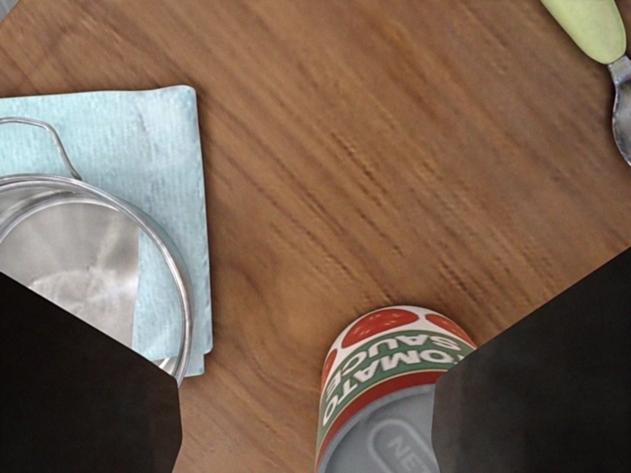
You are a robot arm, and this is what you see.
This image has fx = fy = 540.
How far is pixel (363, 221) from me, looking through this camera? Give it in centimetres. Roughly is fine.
Relative to the camera, pixel (363, 221) sits at a depth of 21cm.
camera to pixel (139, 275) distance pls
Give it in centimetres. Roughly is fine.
The depth of pixel (139, 275) is 21cm.
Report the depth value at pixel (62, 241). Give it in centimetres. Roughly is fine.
Along the camera's viewing axis, pixel (62, 241) is 21cm out.
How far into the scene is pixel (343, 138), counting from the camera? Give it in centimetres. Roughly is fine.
Looking through the camera, pixel (343, 138) is about 21cm away.
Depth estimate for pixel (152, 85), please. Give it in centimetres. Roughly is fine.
Looking through the camera, pixel (152, 85) is about 21cm away.
